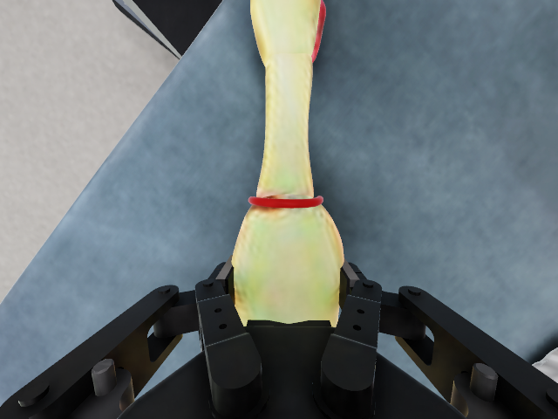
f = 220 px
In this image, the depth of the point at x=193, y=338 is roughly 0.199 meters.
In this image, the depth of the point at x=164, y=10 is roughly 0.268 meters.
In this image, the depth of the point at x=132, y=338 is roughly 0.074 meters.
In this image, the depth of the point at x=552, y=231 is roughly 0.176 meters.
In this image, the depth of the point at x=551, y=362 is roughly 0.181 meters.
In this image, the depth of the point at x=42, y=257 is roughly 0.188 meters.
